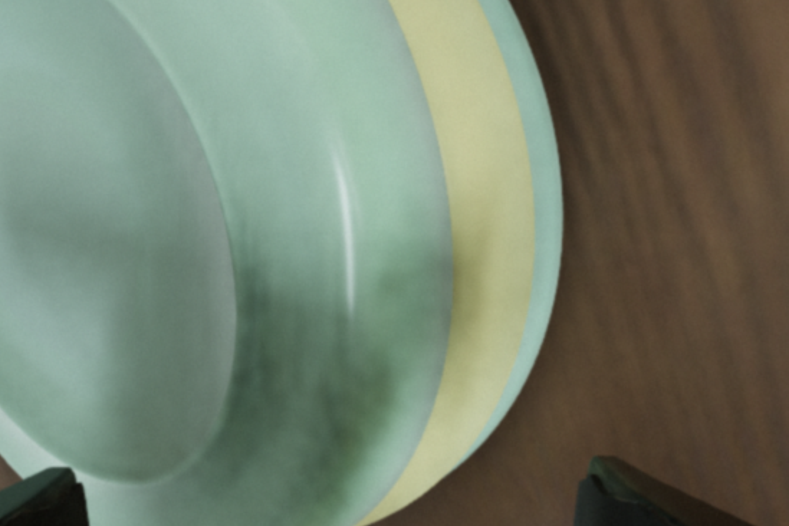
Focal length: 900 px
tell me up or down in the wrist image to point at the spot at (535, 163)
up
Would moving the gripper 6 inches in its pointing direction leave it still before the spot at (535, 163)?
no
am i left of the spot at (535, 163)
yes
